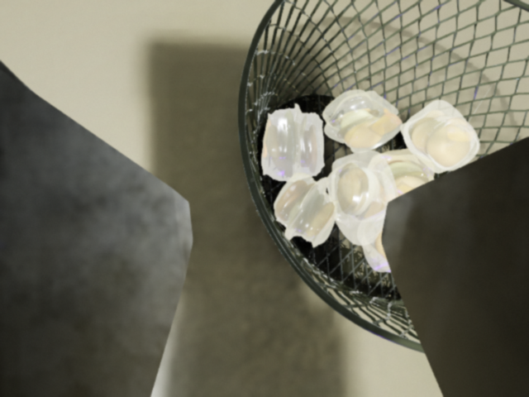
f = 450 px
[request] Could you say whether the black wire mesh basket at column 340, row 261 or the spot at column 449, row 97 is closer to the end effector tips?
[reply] the black wire mesh basket at column 340, row 261
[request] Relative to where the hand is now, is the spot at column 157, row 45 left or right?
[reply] left
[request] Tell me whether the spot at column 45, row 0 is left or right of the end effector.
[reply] left
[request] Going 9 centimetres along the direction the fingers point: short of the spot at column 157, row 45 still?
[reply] yes
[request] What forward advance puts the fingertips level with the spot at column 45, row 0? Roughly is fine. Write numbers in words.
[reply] twenty centimetres
